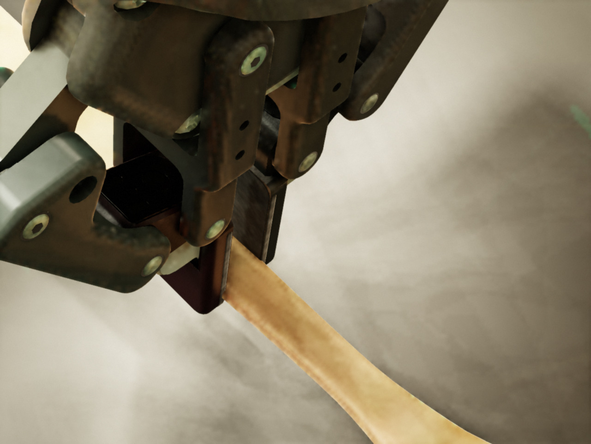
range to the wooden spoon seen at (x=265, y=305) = 29.9 cm
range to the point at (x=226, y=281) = 30.2 cm
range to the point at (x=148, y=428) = 30.9 cm
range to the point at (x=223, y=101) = 22.3 cm
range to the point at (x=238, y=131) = 23.4 cm
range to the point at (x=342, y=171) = 36.2 cm
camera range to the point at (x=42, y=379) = 31.5 cm
